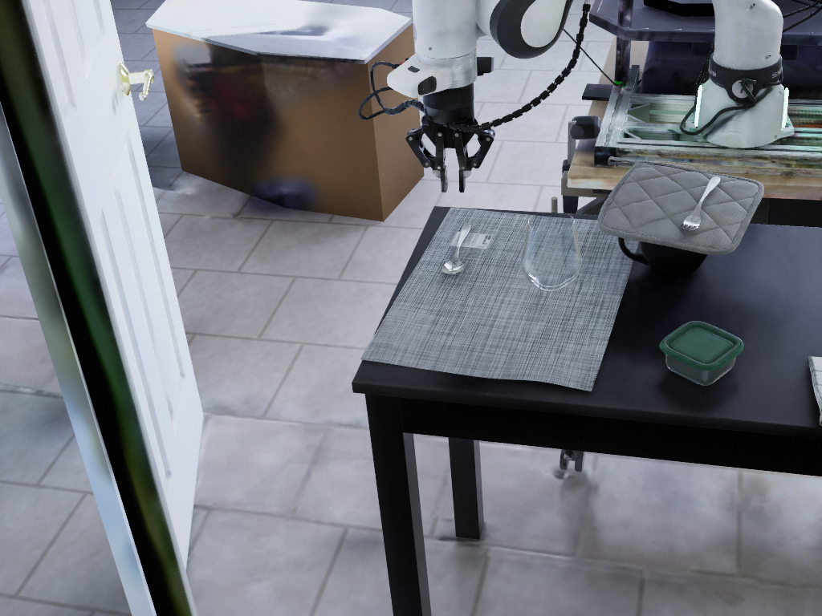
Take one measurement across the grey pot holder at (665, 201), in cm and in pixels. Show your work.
Physical span ≈ 20.8 cm
Edge pixels: (610, 194), (750, 220)
Span in pixels = √((750 - 610)² + (220 - 194)²) = 142 px
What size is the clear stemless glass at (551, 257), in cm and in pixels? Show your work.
Physical span ≈ 12.0 cm
Edge pixels: (551, 211), (551, 291)
Span in pixels = 291 - 211 = 80 px
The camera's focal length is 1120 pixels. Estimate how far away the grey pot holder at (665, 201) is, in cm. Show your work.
Distance = focal length × physical span / span in pixels = 1120 × 20.8 / 142 = 164.1 cm
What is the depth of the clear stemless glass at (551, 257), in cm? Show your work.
Distance = focal length × physical span / span in pixels = 1120 × 12.0 / 80 = 168.0 cm
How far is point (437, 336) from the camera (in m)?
1.614
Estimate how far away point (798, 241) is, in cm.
175.2
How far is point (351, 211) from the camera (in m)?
3.427
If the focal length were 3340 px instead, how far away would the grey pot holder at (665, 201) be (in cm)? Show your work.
Distance = focal length × physical span / span in pixels = 3340 × 20.8 / 142 = 489.2 cm
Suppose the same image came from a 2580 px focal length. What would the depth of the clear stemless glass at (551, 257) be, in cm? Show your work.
Distance = focal length × physical span / span in pixels = 2580 × 12.0 / 80 = 387.0 cm
